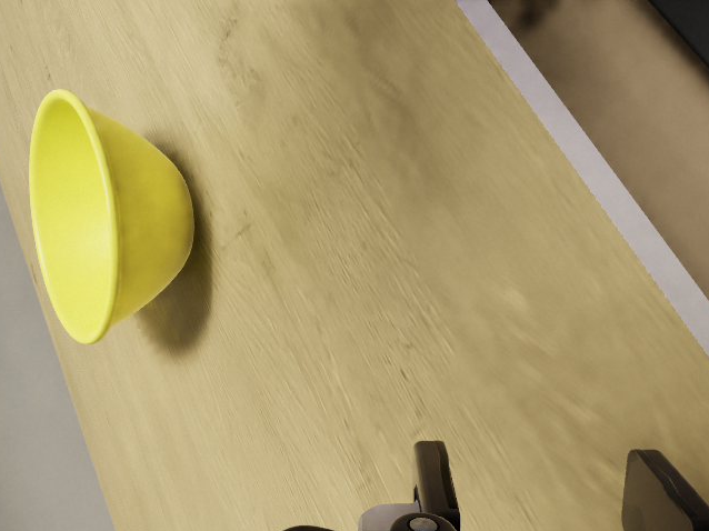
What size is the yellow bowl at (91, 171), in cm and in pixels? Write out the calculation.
Physical span ≈ 13.3 cm
Edges: (94, 109), (129, 316)
Apparent span = √((129 − 94)² + (316 − 109)²) = 210 px
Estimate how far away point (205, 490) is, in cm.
53.4
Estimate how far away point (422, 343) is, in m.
0.322
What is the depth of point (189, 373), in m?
0.525
